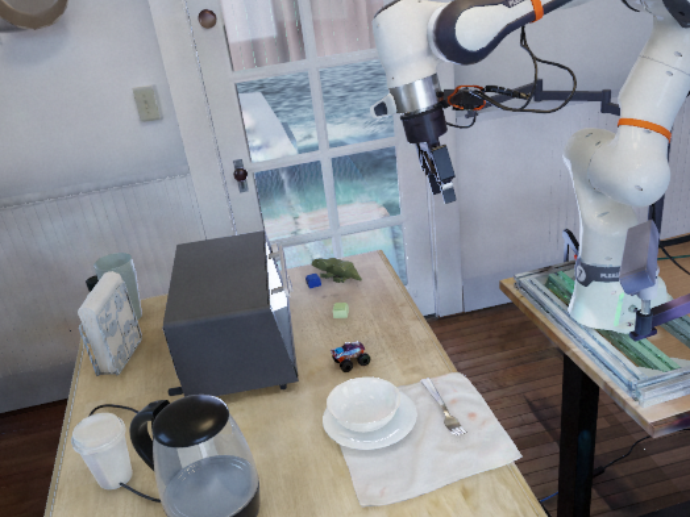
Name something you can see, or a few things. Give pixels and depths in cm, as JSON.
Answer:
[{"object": "white cloth", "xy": [465, 455], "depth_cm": 118.2}, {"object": "green toy dinosaur", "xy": [343, 271], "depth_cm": 176.2}, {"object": "dark grey toaster oven", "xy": [235, 278], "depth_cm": 142.9}, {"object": "white lidded paper cup", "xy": [112, 472], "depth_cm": 119.7}, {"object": "glass electric kettle", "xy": [215, 508], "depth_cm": 103.5}]

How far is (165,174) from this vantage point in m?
2.71

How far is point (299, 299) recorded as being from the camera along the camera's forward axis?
1.73 meters

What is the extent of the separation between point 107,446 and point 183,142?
1690 millimetres

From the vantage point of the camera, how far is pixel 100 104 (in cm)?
256.5

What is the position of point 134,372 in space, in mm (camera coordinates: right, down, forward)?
(-461, 252, 1534)

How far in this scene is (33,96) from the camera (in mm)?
2508

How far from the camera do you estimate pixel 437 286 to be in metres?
3.19

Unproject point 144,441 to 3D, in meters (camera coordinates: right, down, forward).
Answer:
(-0.331, 0.301, 1.144)

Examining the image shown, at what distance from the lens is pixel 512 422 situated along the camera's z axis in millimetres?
2557

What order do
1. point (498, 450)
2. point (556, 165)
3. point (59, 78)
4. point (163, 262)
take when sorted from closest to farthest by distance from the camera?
point (498, 450), point (59, 78), point (163, 262), point (556, 165)

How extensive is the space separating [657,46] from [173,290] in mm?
1015

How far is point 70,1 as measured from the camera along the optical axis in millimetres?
2410

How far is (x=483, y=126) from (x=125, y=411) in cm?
199.0

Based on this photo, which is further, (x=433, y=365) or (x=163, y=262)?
(x=163, y=262)

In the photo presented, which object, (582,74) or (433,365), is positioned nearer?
(433,365)

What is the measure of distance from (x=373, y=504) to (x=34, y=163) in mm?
2042

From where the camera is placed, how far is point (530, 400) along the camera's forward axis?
8.724ft
